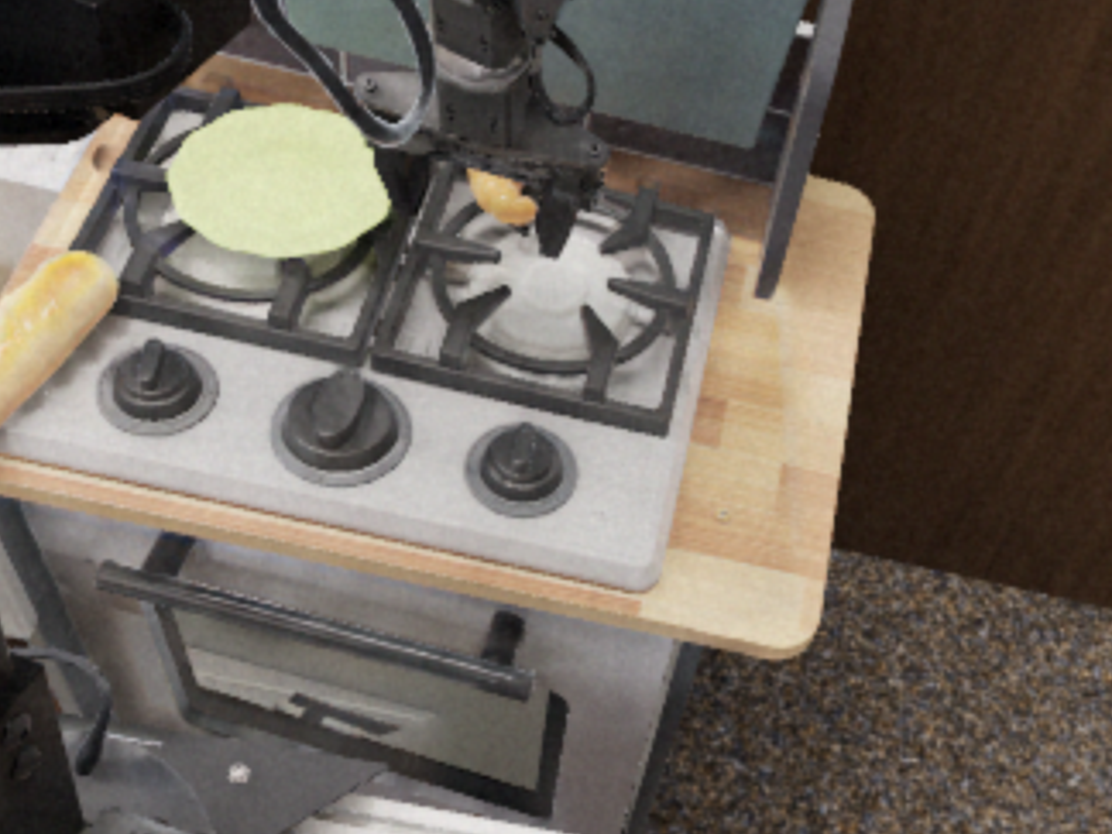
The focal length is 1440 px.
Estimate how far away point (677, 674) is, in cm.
68.2
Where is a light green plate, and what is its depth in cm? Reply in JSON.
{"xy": [248, 159], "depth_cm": 66.6}
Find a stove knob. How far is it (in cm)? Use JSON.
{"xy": [320, 437], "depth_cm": 59.4}
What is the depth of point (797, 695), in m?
1.213
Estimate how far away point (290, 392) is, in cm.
62.5
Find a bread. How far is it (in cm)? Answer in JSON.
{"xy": [70, 290], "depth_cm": 60.0}
